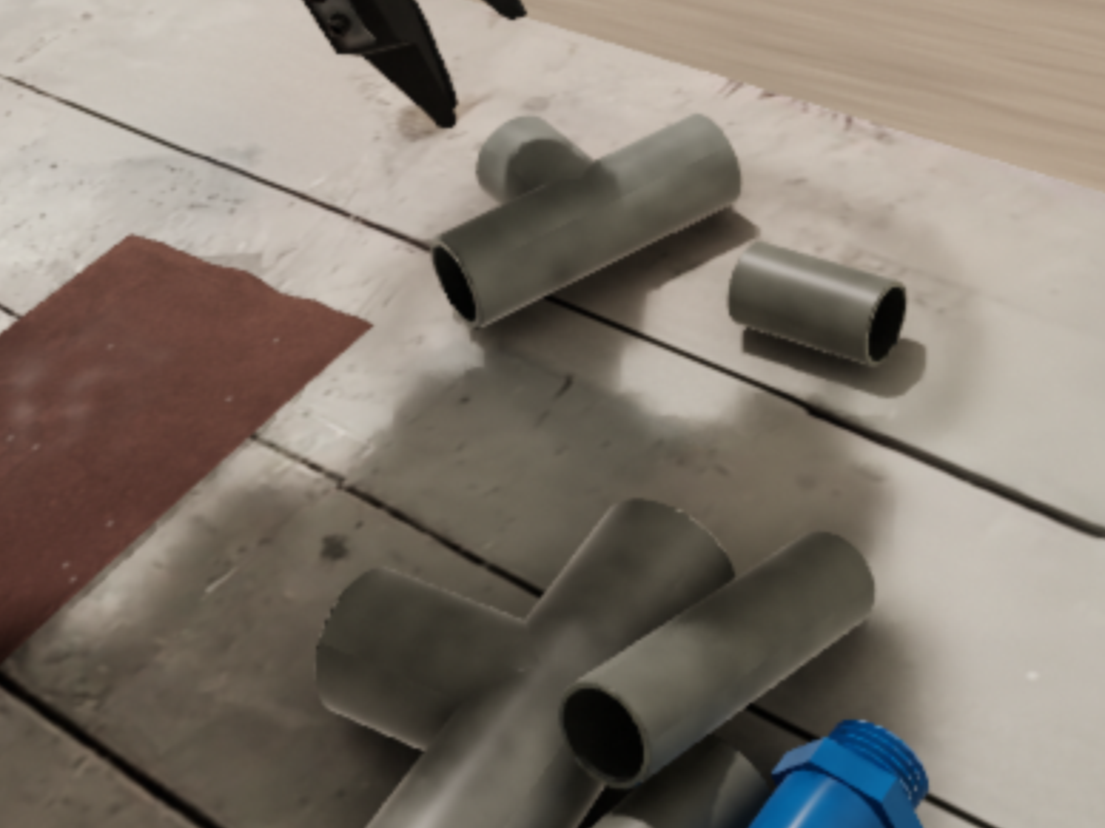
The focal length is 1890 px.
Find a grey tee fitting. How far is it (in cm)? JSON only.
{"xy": [514, 266], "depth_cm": 48.3}
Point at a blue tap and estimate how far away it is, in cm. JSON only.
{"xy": [867, 783], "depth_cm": 34.0}
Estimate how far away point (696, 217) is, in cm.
50.6
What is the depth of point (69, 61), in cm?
64.6
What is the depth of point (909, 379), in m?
0.455
